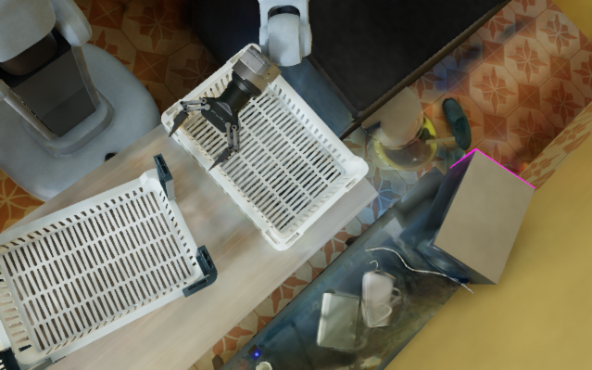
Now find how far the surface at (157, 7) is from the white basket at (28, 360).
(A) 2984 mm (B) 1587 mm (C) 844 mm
B

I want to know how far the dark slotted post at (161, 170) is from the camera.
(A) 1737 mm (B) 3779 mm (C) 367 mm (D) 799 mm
D

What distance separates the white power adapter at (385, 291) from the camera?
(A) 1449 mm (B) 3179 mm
A

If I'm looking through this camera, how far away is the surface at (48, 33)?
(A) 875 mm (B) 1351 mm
A

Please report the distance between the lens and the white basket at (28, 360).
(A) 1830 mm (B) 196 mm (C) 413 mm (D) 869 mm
D

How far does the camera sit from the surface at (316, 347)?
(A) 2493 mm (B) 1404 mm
B

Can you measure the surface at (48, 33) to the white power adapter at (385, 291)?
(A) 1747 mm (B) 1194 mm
B

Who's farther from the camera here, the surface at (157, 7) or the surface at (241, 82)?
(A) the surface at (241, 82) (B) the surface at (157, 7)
B

